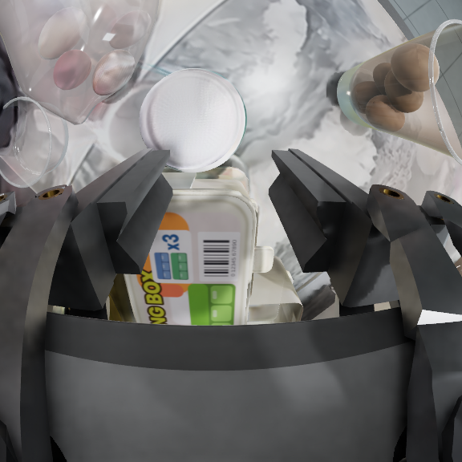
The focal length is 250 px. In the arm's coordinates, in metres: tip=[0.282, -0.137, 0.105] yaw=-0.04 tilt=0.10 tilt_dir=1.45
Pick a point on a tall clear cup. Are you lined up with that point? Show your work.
Tall clear cup: pixel (396, 100)
Going straight down, the gripper lands at: (220, 159)
Gap right in the picture ≈ 0.100 m
Gap up in the picture ≈ 0.046 m
Picture right, in the arm's axes = (cos(yaw), sin(yaw)) = (cos(-0.04), sin(-0.04)) = (0.999, -0.040)
Picture up, in the arm's axes = (-sin(yaw), cos(yaw)) = (0.040, 0.999)
Move = gap right × picture right + gap up × picture up = 0.100 × (0.999, -0.040) + 0.046 × (0.040, 0.999) = (0.102, 0.042) m
Target = tip + move = (0.282, -0.137) + (0.102, 0.042) = (0.384, -0.095) m
Length of the move = √(0.102² + 0.042²) = 0.110 m
Lined up (within 0.02 m)? 0.110 ≥ 0.02, so no
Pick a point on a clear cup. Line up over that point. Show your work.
Clear cup: pixel (14, 166)
Going straight down, the gripper lands at: (220, 159)
Gap right in the picture ≈ -0.213 m
Gap up in the picture ≈ 0.002 m
Picture right, in the arm's axes = (cos(yaw), sin(yaw)) = (cos(-0.04), sin(-0.04)) = (0.999, -0.040)
Picture up, in the arm's axes = (-sin(yaw), cos(yaw)) = (0.040, 0.999)
Move = gap right × picture right + gap up × picture up = -0.213 × (0.999, -0.040) + 0.002 × (0.040, 0.999) = (-0.213, 0.011) m
Target = tip + move = (0.282, -0.137) + (-0.213, 0.011) = (0.069, -0.126) m
Length of the move = √((-0.213)² + 0.011²) = 0.213 m
Lined up already (within 0.02 m)? 0.213 ≥ 0.02, so no
